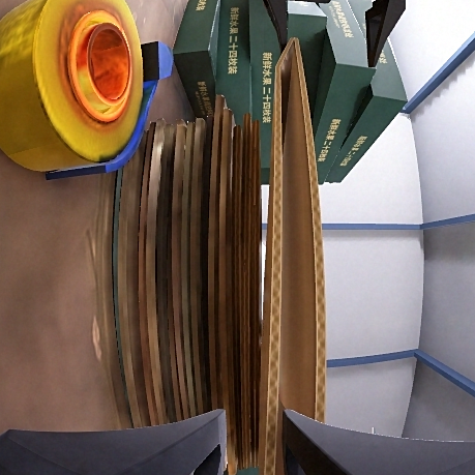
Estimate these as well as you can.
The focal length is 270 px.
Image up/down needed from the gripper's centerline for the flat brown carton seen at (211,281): up
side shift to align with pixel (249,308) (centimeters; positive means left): 0.8
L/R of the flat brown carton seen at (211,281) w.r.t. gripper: left
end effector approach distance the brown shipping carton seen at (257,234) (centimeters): 16.0
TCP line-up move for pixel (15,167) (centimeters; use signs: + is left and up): (15.1, 11.3)
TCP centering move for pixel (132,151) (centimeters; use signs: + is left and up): (9.4, 14.2)
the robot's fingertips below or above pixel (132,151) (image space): below
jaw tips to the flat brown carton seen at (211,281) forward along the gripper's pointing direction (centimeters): 13.6
